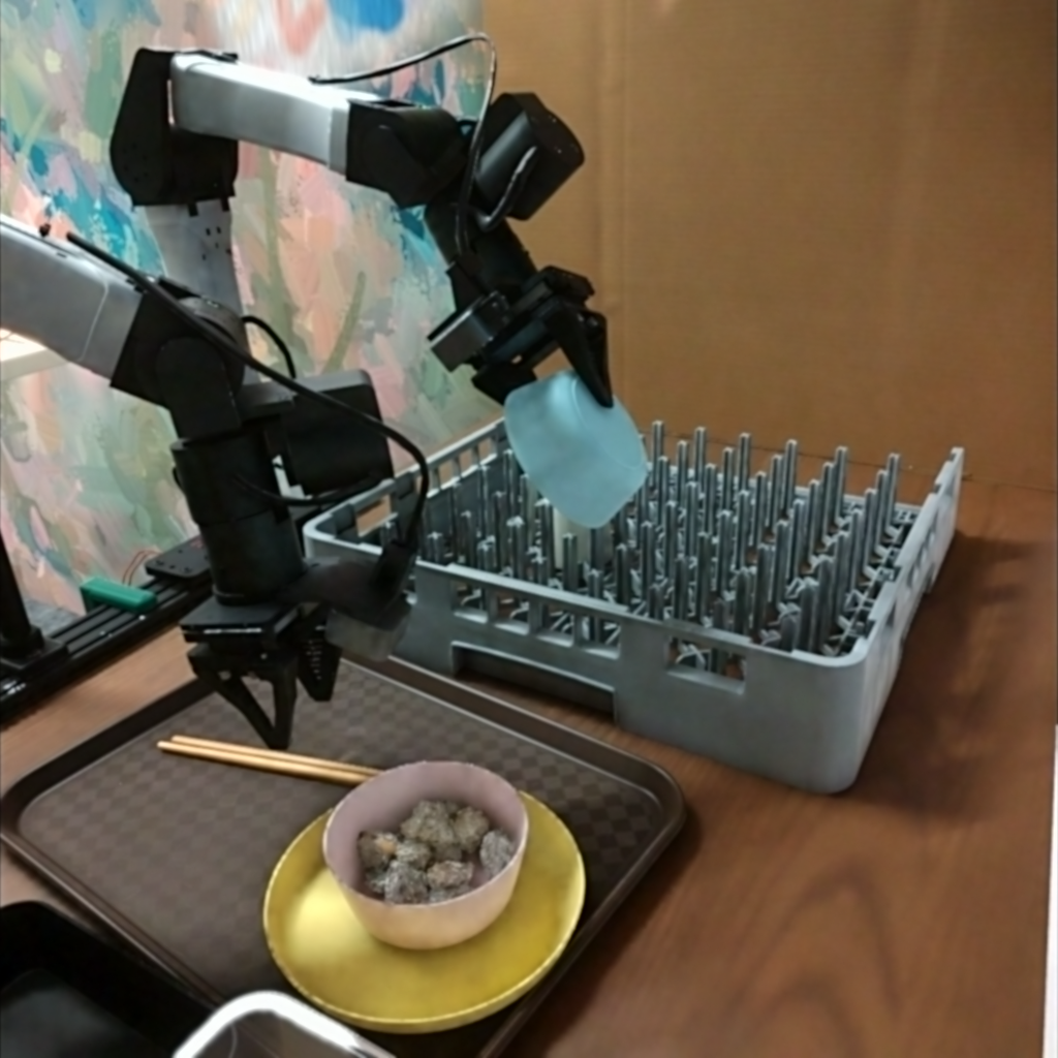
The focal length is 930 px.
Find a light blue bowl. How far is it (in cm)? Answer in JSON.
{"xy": [571, 429], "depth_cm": 62.4}
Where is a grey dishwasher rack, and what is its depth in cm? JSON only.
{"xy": [746, 720], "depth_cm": 64.8}
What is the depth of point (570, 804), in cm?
63.2
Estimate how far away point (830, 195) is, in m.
1.09
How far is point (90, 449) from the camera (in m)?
2.16
